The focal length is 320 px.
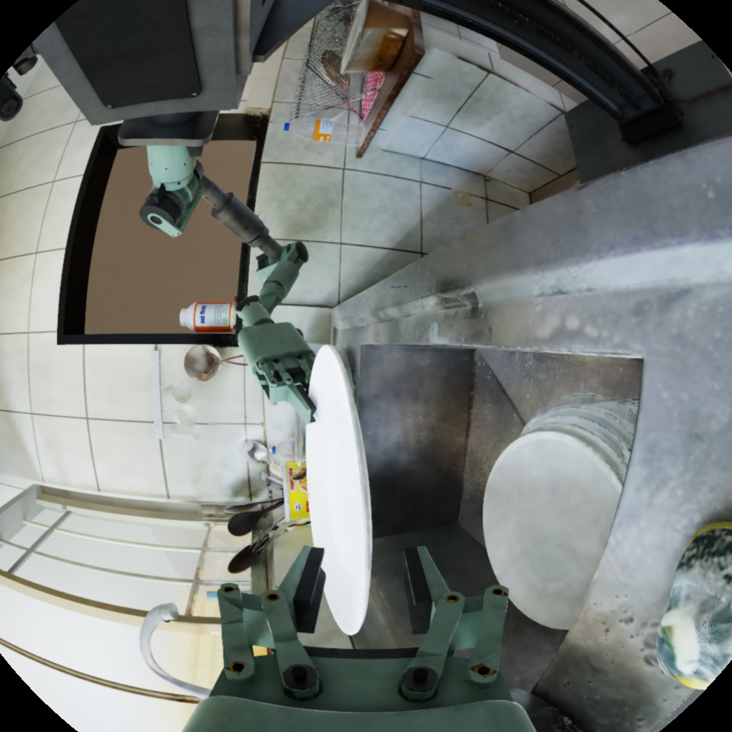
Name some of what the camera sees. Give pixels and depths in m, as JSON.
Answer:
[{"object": "white plate", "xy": [344, 443], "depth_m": 0.273}, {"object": "drinking glasses", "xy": [182, 428], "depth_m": 0.823}, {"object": "tap spout", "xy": [153, 618], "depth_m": 0.231}, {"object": "water bottle", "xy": [318, 132], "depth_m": 0.868}, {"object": "white container", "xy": [225, 318], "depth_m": 0.959}, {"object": "tub", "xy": [383, 41], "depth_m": 0.534}]

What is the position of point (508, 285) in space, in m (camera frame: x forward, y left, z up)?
(0.238, -0.115, 0.065)

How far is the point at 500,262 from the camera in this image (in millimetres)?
240

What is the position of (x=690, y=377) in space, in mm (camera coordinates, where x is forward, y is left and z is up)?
(100, -160, -6)

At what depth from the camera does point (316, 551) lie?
154mm

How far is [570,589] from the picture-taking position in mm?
270

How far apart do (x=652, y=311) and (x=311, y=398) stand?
1.122ft

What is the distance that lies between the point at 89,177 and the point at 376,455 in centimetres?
140.8

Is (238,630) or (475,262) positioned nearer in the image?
(238,630)

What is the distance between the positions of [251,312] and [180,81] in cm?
39.3

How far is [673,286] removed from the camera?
0.108 metres

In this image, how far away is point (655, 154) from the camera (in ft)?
1.280

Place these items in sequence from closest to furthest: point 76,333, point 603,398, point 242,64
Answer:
point 242,64 < point 603,398 < point 76,333

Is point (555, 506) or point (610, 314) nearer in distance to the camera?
point (610, 314)

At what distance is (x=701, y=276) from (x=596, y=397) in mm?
272

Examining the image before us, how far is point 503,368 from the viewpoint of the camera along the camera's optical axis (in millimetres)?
687

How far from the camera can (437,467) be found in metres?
0.785

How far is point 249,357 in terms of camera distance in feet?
1.418
